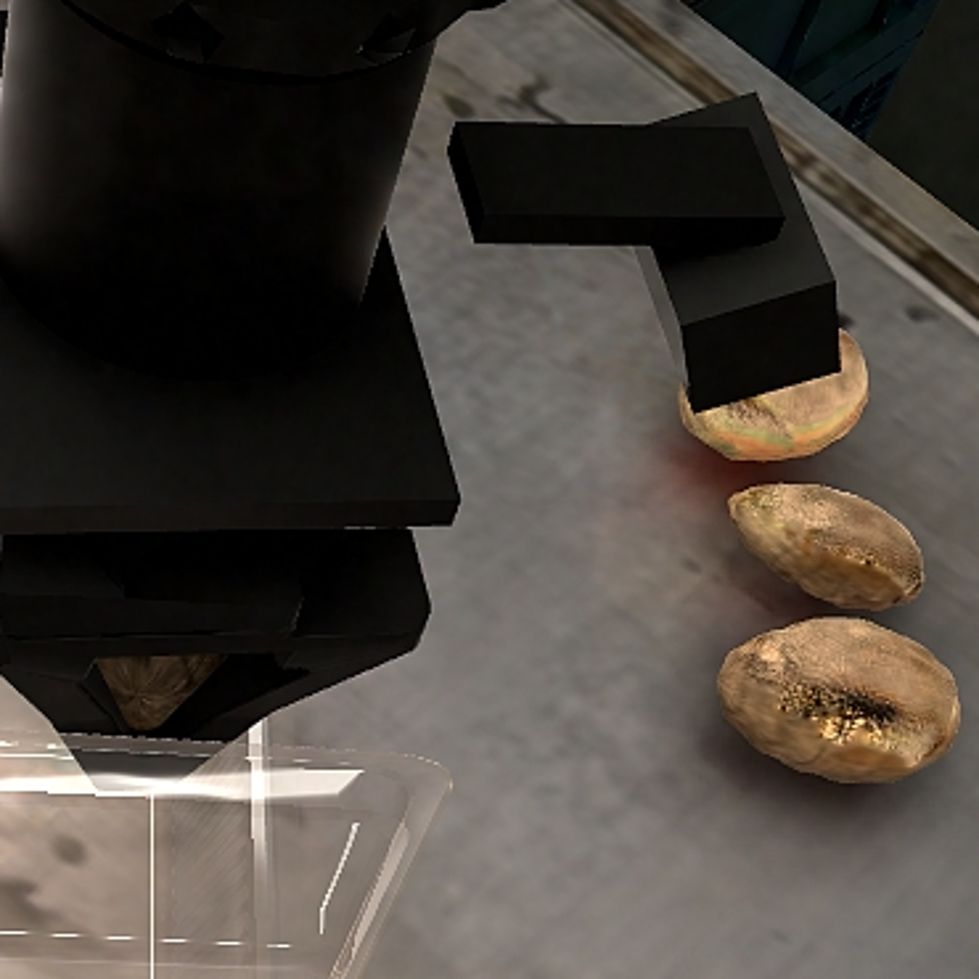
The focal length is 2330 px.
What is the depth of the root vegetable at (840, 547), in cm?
54.4
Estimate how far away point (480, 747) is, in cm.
52.9
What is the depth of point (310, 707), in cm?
52.7
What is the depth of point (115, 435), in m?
0.320
